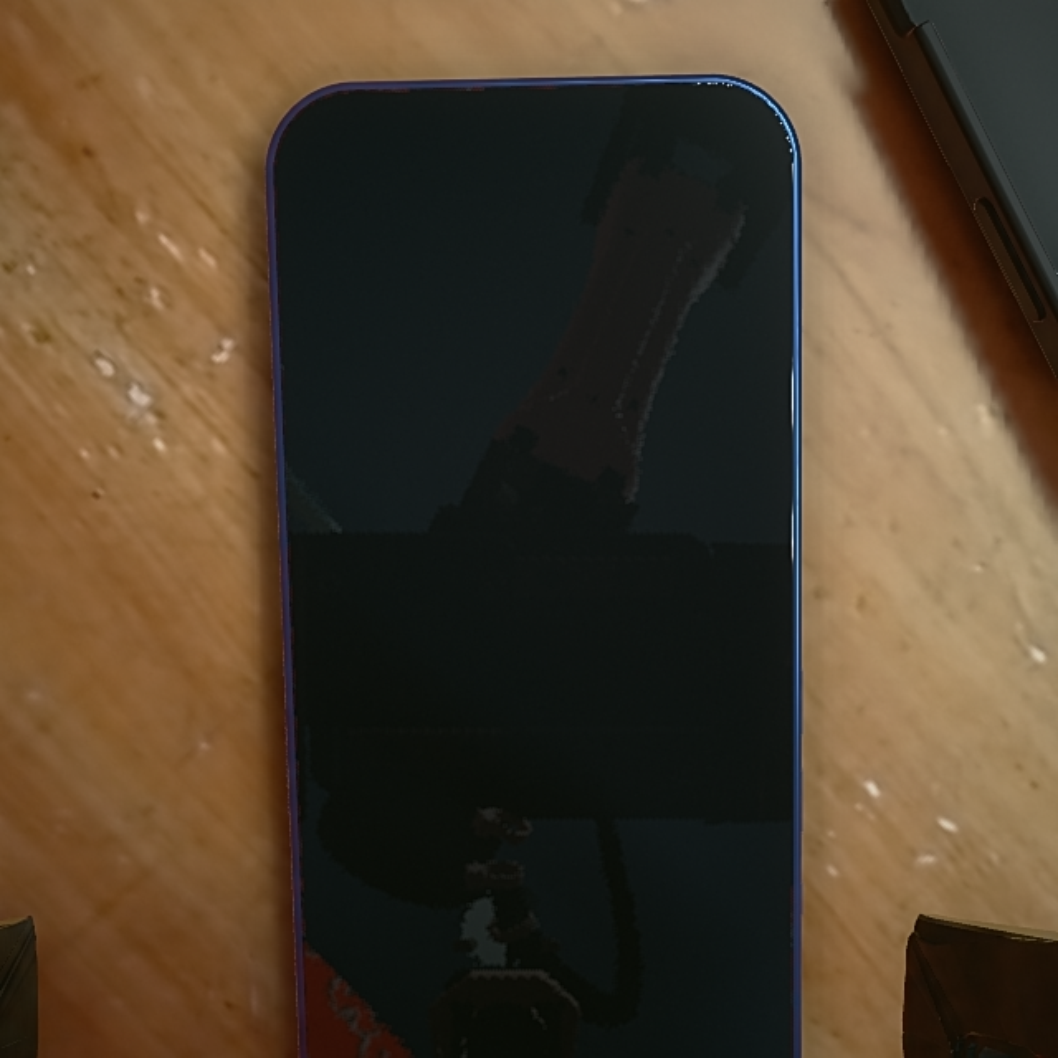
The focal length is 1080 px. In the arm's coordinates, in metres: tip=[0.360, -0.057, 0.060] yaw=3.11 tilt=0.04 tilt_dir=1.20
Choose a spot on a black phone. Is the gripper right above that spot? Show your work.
Black phone: pixel (566, 804)
Spot straight below the gripper: (493, 851)
Gap right in the image ≈ 0.010 m
Gap up in the image ≈ 0.006 m
Image right, in the arm's axes = (cos(yaw), sin(yaw)) = (cos(3.11), sin(3.11)) = (-1.000, 0.032)
Image up, in the arm's axes = (-sin(yaw), cos(yaw)) = (-0.032, -1.000)
Move = gap right · image right + gap up · image up = 0.010 · (-1.000, 0.032) + 0.006 · (-0.032, -1.000) = (-0.010, -0.006) m
Goal = tip + move = (0.360, -0.057) + (-0.010, -0.006) = (0.350, -0.063) m
Length of the move = √((-0.010)² + (-0.006)²) = 0.012 m
Lined up (within 0.02 m)? 0.012 < 0.02, so yes
